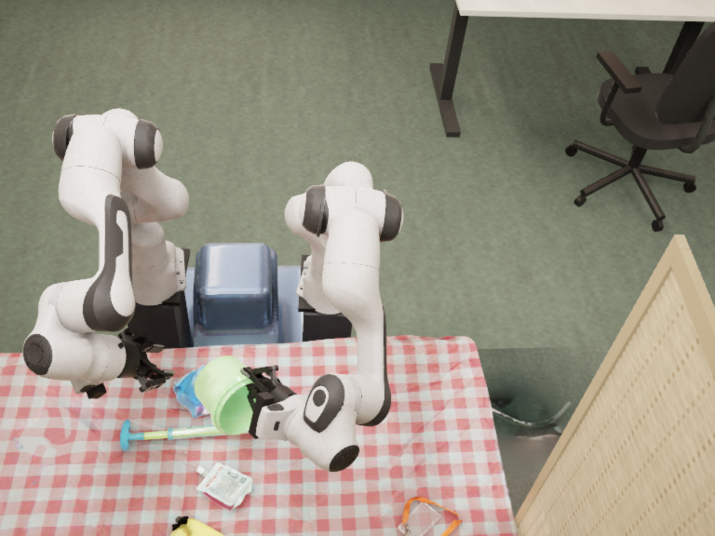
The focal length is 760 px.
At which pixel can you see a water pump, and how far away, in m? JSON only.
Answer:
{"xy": [186, 432], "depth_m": 1.850}

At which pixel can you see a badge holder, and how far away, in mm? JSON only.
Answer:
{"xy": [417, 520], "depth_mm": 1774}

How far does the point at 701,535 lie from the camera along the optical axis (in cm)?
103.7

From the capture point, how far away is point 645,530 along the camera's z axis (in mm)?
1194

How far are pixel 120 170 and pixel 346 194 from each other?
449 mm

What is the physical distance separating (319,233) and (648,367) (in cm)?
68.6

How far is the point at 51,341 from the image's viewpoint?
1307 mm

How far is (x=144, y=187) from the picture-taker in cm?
180.0

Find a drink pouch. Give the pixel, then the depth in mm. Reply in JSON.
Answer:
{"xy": [224, 478], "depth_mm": 1773}

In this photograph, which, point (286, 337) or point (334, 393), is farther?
point (286, 337)

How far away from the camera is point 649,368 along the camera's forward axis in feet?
3.84

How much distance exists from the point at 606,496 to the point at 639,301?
1.226 ft

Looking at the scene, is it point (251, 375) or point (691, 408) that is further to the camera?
point (251, 375)

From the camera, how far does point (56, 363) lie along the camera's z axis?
130.9cm

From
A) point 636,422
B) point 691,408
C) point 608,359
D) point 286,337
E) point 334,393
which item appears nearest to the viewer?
point 691,408

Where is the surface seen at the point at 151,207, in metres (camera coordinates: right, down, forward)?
(-0.500, -0.148, 1.853)

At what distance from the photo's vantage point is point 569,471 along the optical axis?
1.49 m

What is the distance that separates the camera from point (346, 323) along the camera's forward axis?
2.18 metres

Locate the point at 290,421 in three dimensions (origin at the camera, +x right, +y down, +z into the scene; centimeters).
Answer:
(-13.0, 30.0, 149.8)

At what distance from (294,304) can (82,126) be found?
1.24m
